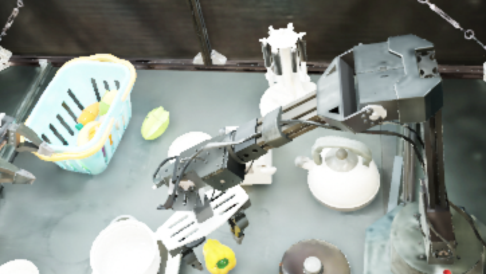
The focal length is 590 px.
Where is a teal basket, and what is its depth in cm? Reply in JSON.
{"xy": [53, 101], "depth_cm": 126.6}
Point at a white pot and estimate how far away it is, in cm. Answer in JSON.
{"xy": [113, 257], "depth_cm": 103.5}
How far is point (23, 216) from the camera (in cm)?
119.6
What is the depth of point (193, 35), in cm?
133.2
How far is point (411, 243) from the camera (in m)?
0.858
